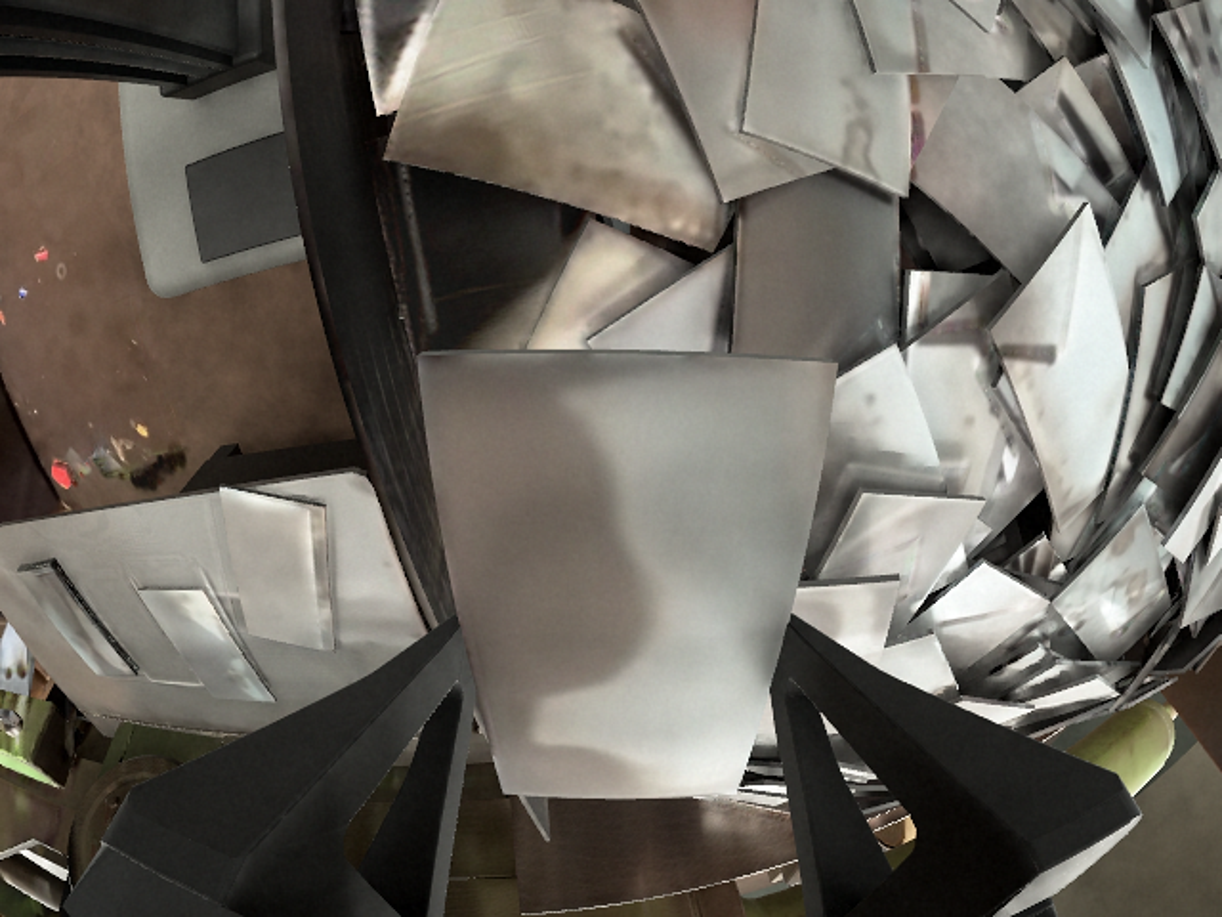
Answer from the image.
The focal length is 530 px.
the loose metal plate at (x=634, y=539) - width: 62mm
3D dist the loose metal plate at (x=634, y=539) to the flat metal plate at (x=707, y=71): 124mm
closer to camera (the flat metal plate at (x=707, y=71) vs the loose metal plate at (x=634, y=539)): the loose metal plate
